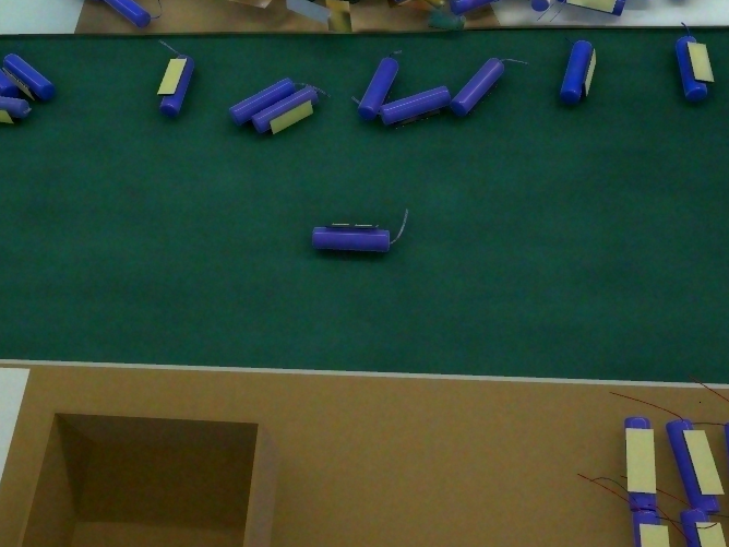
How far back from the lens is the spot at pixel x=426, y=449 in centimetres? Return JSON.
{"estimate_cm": 60}
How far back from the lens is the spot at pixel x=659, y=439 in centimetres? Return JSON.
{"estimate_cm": 59}
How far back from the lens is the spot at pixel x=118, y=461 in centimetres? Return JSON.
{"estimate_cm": 60}
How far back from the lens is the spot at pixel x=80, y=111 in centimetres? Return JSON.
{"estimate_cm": 78}
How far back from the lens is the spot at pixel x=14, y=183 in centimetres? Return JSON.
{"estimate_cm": 74}
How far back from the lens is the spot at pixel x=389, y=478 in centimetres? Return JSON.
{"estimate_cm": 59}
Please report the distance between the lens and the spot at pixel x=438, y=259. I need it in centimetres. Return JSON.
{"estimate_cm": 68}
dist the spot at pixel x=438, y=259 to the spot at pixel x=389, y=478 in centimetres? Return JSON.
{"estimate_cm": 19}
